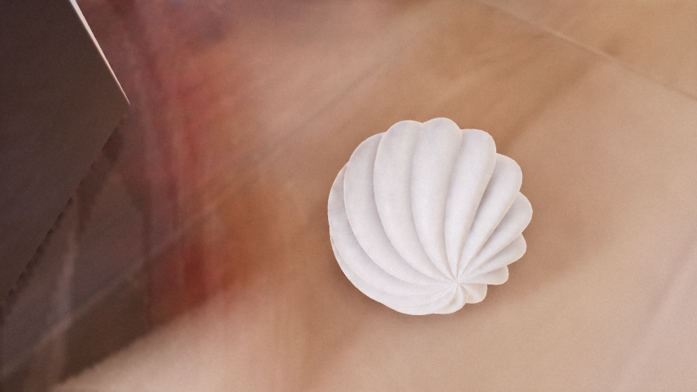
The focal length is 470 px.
depth to the white ribbed ornament at [425, 207]:
4.7 in.
point [575, 152] z-depth:
8.0 in.
depth reading for point [26, 48]:
4.8 in.
measured depth of point [441, 82]:
9.0 in.
farther of point [177, 154] and point [194, 13]:
Point [194, 13].
3D distance between point [177, 154] and the white ribbed ornament at [425, 207]:
5.2 in.
